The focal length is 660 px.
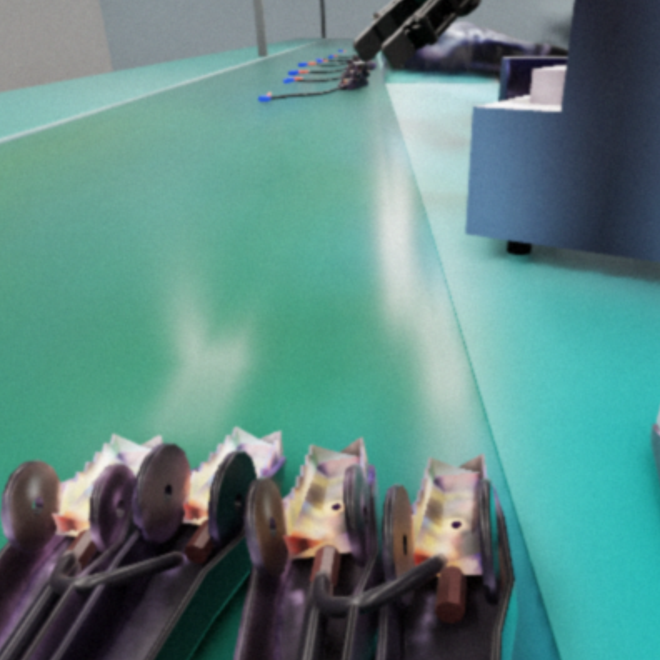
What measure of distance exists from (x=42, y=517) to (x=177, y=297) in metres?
0.222

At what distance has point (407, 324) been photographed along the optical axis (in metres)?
0.343

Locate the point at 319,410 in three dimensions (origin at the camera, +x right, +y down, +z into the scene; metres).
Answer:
(-0.004, 0.033, 0.263)

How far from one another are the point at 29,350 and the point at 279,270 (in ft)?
0.515

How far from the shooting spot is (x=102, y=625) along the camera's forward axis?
5.92 inches

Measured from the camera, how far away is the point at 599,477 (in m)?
0.204

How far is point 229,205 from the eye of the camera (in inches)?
23.60

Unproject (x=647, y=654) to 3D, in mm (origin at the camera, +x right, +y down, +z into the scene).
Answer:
(75, 76, 138)

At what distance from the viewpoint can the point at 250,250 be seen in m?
0.473

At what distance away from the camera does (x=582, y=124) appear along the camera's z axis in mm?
371

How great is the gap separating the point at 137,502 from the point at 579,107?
31.8 cm

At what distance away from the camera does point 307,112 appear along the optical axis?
125.9 cm

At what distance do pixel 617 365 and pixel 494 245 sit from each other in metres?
0.189

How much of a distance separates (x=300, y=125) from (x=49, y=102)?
59.5 centimetres

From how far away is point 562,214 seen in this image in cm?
39.1

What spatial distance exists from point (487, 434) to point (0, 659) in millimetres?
168

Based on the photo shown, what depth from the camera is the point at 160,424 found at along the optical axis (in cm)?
25.9

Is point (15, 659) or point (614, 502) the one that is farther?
point (614, 502)

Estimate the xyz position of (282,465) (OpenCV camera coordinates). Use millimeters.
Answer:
(-15, 44, 208)

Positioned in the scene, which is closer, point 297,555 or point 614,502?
point 297,555
